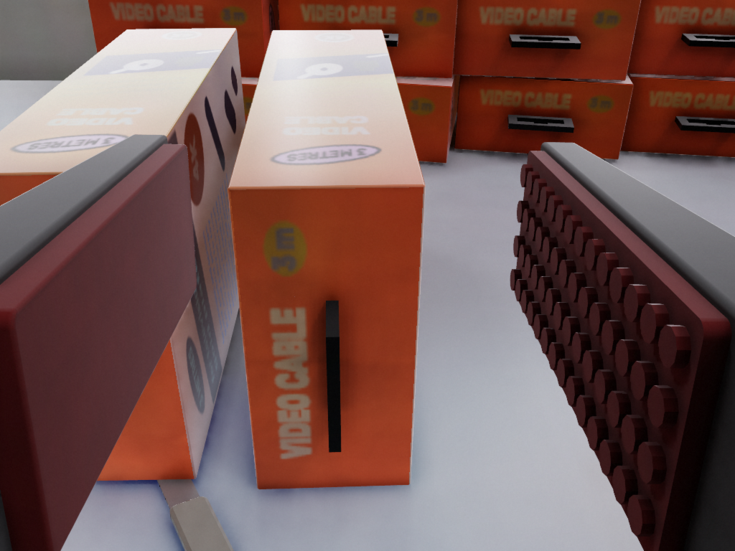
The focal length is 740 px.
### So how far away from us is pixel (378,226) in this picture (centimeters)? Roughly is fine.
18 cm.

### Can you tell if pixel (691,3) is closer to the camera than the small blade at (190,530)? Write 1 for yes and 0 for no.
0

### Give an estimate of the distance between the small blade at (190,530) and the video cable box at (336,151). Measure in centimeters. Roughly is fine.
11 cm.

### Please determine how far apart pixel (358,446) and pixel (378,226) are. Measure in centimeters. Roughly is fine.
7 cm.

